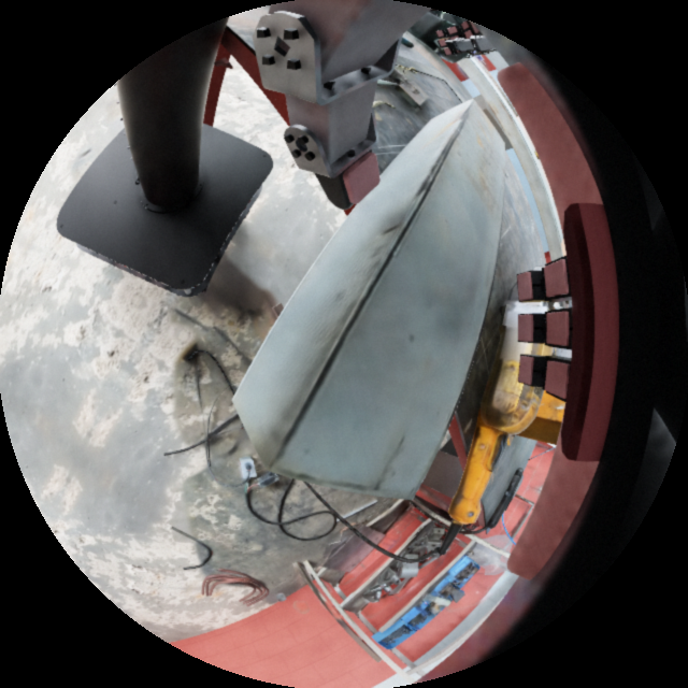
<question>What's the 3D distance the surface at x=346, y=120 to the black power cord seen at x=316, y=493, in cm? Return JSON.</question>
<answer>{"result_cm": 66.5}</answer>
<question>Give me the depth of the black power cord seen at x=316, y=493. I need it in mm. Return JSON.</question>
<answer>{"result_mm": 529}</answer>
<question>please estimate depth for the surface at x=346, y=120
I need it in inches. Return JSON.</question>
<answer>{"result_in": 2.3}</answer>
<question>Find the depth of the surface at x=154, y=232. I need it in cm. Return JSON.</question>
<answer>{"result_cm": 44.6}</answer>
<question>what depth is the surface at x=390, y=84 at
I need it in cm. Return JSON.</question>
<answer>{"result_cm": 21.9}</answer>
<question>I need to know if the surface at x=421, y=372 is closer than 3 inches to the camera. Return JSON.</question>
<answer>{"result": false}</answer>
